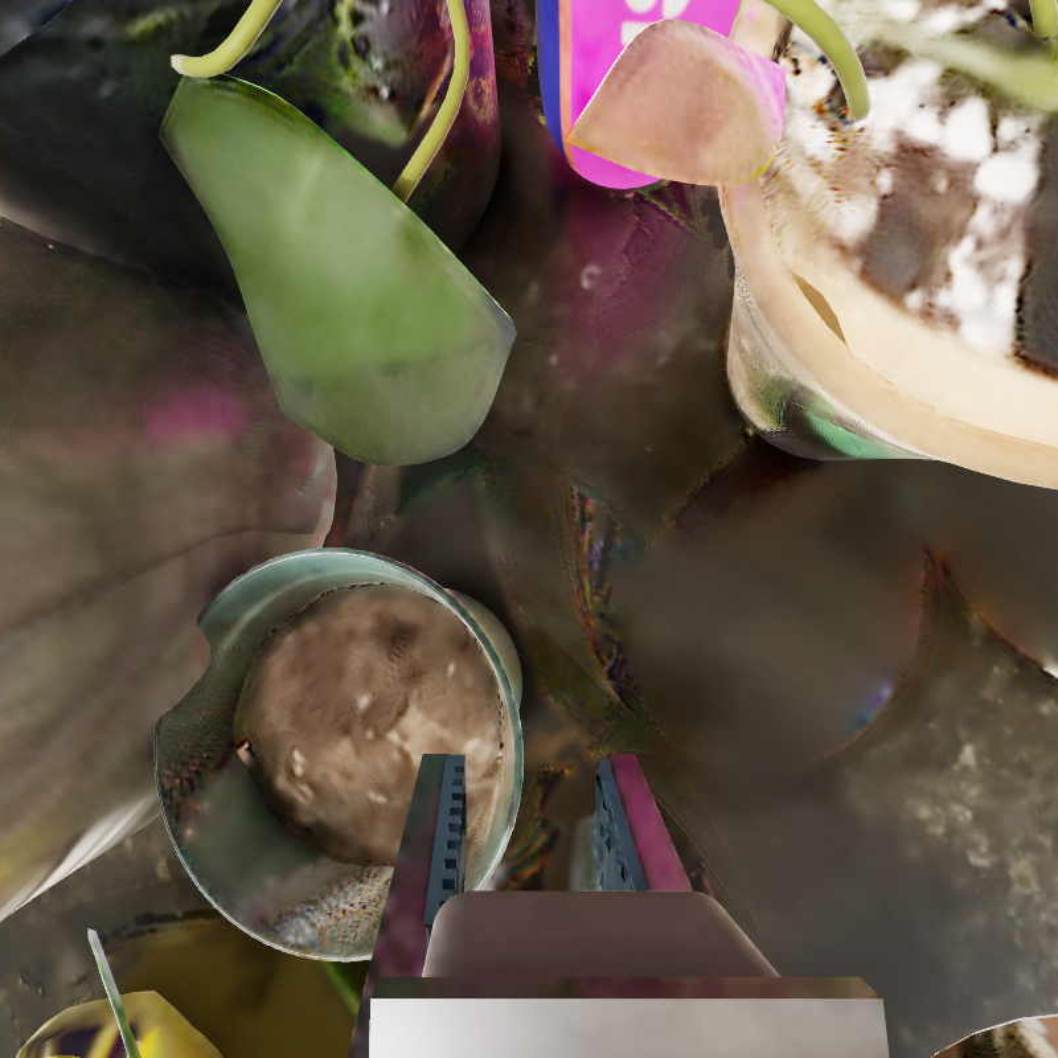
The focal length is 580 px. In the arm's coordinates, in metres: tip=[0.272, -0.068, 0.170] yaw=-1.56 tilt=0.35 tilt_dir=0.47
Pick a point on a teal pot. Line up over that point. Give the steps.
Teal pot: pixel (312, 921)
Going straight down, the gripper lands at: (554, 706)
Offset right in the image ≈ -0.054 m
Offset up in the image ≈ -0.035 m
Image right, in the arm's axes = (cos(yaw), sin(yaw)) = (cos(-1.56), sin(-1.56)) = (0.011, -1.000)
Image up, in the arm's axes = (-sin(yaw), cos(yaw)) = (1.000, 0.011)
Move = offset right × image right + offset up × image up = -0.054 × (0.011, -1.000) + (-0.035) × (1.000, 0.011) = (-0.036, 0.054) m
New position = tip + move = (0.272, -0.068) + (-0.036, 0.054) = (0.236, -0.014) m
Length of the move = √((-0.036)² + 0.054²) = 0.065 m
Lined up before moving (within 0.02 m)? 0.065 ≥ 0.02, so no
